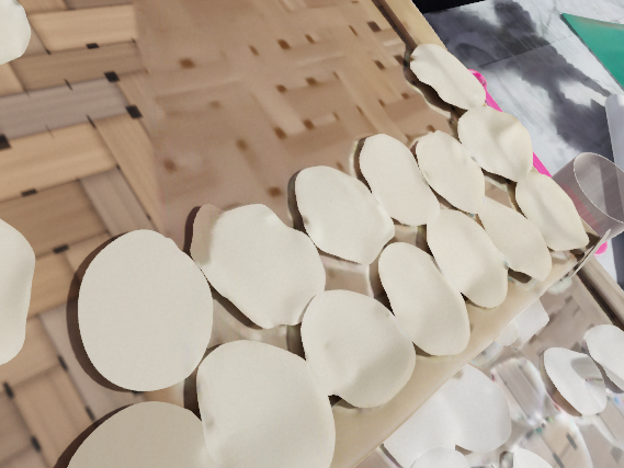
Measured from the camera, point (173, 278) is 288 millimeters away.
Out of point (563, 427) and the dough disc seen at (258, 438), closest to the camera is the dough disc seen at (258, 438).
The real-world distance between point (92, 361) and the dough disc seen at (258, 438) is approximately 70 millimeters.
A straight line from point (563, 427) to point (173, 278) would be 253 millimeters long.
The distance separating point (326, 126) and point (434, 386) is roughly 149 millimeters.
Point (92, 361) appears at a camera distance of 250 millimeters.
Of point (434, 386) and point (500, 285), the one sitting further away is point (500, 285).
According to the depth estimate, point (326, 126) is 403 millimeters from the camera.
